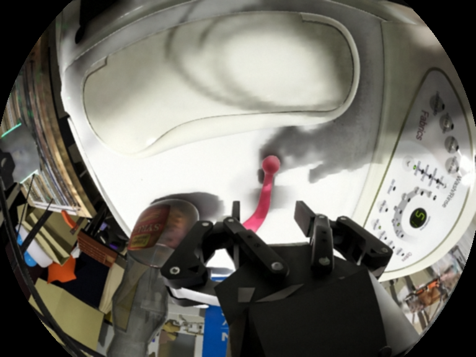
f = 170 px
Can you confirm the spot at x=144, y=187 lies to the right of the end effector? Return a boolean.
False
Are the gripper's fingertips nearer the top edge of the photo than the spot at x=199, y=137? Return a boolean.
False.
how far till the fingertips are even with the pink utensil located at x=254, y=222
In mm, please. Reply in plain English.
The approach-axis offset between the TCP and the pink utensil located at x=254, y=222 is 51 millimeters.
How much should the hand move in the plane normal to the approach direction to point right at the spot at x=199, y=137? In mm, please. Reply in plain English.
To line the gripper up with the spot at x=199, y=137 in its own frame, it should move 71 millimeters left and 71 millimeters up.
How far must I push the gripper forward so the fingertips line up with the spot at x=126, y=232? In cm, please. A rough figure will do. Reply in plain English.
For the fingertips to be even with the spot at x=126, y=232, the arm must advance 10 centimeters.
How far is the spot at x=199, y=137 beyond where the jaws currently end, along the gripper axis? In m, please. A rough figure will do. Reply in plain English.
Ignoring sideways offset, the spot at x=199, y=137 is ahead of the fingertips along the approach axis by 0.02 meters.
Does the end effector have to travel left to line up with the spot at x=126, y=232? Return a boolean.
True
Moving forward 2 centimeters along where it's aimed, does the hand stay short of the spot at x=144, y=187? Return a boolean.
True
